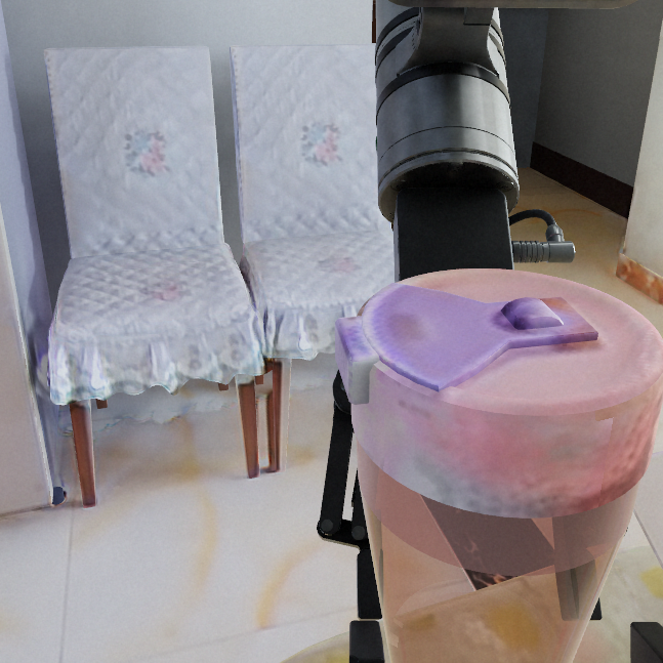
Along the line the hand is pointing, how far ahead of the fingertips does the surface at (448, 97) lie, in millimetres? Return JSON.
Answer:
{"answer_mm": 92}
